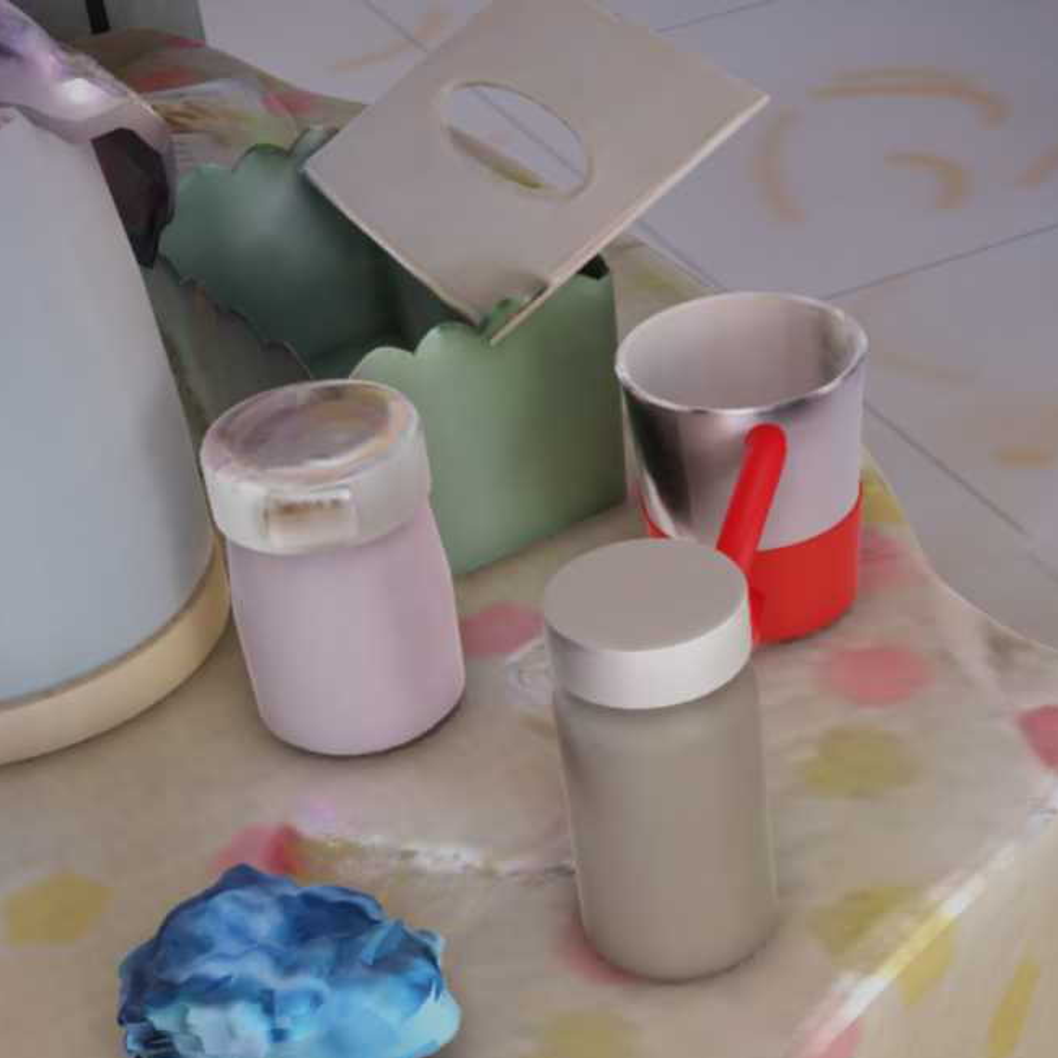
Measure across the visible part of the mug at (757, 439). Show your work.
Real span ≈ 10.6 cm
Edge pixels: (728, 293), (796, 635)
Span in the image = sqrt((796 - 728)^2 + (635 - 293)^2) = 349 px
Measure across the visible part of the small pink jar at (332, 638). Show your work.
Real span ≈ 6.2 cm
Edge pixels: (244, 655), (456, 615)
Span in the image = sqrt((456 - 244)^2 + (655 - 615)^2) = 216 px
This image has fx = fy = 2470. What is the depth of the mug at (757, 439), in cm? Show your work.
Depth = focal length * real span / span in the image = 2470 * 10.6 / 349 = 75.0 cm
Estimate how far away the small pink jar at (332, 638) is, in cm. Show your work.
Depth = focal length * real span / span in the image = 2470 * 6.2 / 216 = 70.9 cm
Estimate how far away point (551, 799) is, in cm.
70.0
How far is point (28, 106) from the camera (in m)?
0.669
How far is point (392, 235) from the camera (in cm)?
81.7
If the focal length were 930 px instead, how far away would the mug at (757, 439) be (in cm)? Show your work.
Depth = focal length * real span / span in the image = 930 * 10.6 / 349 = 28.2 cm
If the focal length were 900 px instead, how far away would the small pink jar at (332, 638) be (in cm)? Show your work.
Depth = focal length * real span / span in the image = 900 * 6.2 / 216 = 25.8 cm
